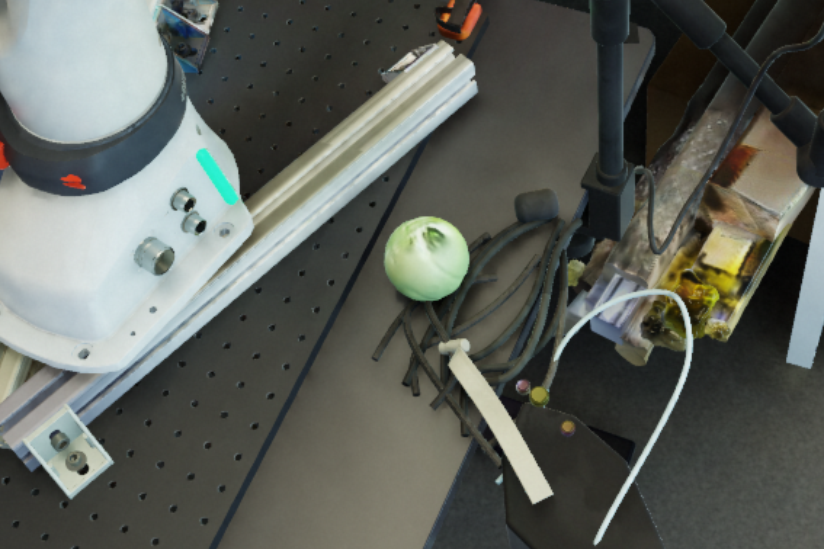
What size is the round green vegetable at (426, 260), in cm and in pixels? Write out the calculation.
Physical size ≈ 6.2 cm
Endpoints: (426, 216), (426, 300)
Apparent size = 300 - 216 = 84 px
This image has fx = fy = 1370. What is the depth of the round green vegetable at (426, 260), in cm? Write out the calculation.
Depth = focal length * physical size / apparent size = 1370 * 6.2 / 84 = 101.1 cm
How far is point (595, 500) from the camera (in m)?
0.923
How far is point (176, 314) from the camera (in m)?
1.004
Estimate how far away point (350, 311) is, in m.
1.046
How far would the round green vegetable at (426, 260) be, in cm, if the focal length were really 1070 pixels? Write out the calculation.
Depth = focal length * physical size / apparent size = 1070 * 6.2 / 84 = 79.0 cm
